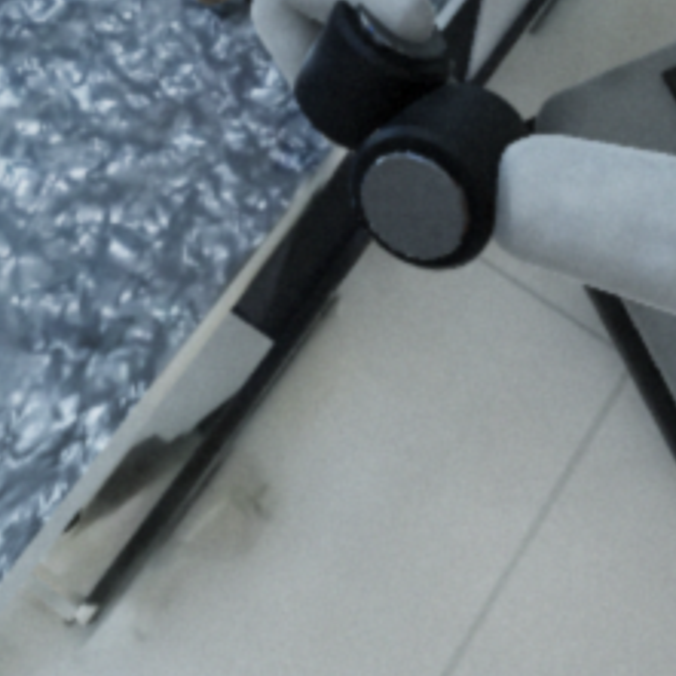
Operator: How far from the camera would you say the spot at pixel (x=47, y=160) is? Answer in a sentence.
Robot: The camera sees the spot at pixel (x=47, y=160) at a depth of 22.2 in.
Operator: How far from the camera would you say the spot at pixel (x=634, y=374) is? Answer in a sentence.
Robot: The camera sees the spot at pixel (x=634, y=374) at a depth of 34.8 in.
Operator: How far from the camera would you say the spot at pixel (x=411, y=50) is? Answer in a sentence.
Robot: The camera sees the spot at pixel (x=411, y=50) at a depth of 12.7 in.
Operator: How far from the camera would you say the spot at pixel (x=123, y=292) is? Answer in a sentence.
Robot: The camera sees the spot at pixel (x=123, y=292) at a depth of 21.6 in.
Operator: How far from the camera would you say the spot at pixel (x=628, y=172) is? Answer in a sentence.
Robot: The camera sees the spot at pixel (x=628, y=172) at a depth of 11.1 in.
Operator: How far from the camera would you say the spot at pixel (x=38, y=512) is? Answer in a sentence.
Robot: The camera sees the spot at pixel (x=38, y=512) at a depth of 21.0 in.
